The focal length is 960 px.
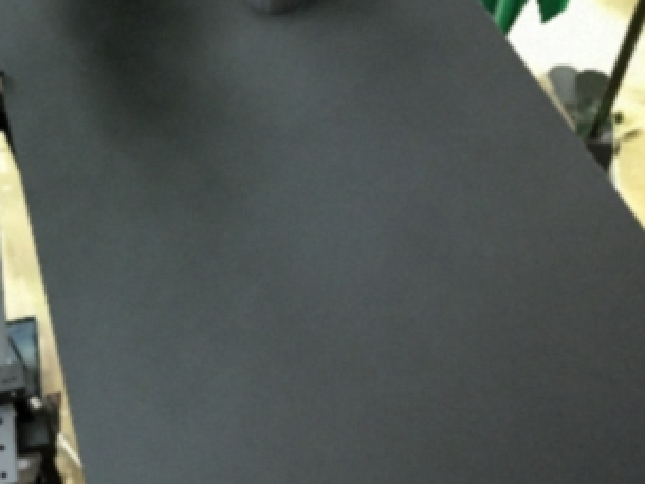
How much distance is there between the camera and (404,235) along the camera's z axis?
3.834 feet

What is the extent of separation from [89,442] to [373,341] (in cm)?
32.4

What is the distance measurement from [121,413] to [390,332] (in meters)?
0.305

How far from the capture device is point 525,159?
4.100ft

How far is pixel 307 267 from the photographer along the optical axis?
44.55 inches

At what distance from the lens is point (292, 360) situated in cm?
106.1

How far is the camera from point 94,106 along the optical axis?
125.2 cm

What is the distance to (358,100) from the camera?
50.77 inches

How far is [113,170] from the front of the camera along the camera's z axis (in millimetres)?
1192

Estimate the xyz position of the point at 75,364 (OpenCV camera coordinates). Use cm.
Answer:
(-26.9, 13.6, 103.3)

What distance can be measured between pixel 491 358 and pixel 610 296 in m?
0.159

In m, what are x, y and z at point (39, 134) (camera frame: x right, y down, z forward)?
(-0.369, -0.141, 1.217)

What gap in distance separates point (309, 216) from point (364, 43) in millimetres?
312

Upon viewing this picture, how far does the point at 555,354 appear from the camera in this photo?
1.095 m

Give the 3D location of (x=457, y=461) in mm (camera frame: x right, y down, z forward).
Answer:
(129, 217, 1014)

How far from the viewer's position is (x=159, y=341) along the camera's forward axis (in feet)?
3.474

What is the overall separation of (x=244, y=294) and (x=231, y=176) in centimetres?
17.4

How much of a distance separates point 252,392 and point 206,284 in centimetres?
14.3
